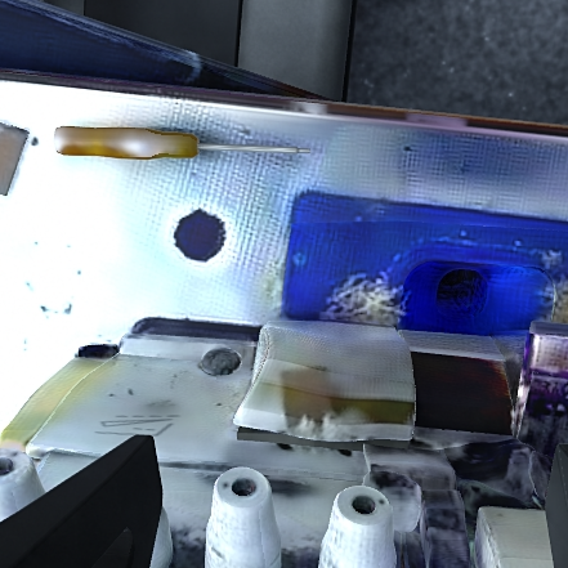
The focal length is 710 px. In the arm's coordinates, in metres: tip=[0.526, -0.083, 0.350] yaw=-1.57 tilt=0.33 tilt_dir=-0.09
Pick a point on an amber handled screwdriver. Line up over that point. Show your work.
Amber handled screwdriver: pixel (101, 139)
Going straight down, the gripper lands at: (347, 258)
Offset right in the image ~ -0.125 m
Offset up in the image ~ 0.061 m
Image right, in the arm's axes = (cos(yaw), sin(yaw)) = (cos(-1.57), sin(-1.57)) = (0.001, -1.000)
Image up, in the arm's axes = (-sin(yaw), cos(yaw)) = (1.000, 0.001)
Move = offset right * image right + offset up * image up = -0.125 * (0.001, -1.000) + 0.061 * (1.000, 0.001) = (0.061, 0.125) m
Goal = tip + move = (0.526, -0.083) + (0.061, 0.125) = (0.587, 0.042) m
Distance to move = sqrt(0.061**2 + 0.125**2) = 0.139 m
Lined up before the move (within 0.02 m)? 0.139 >= 0.02, so no
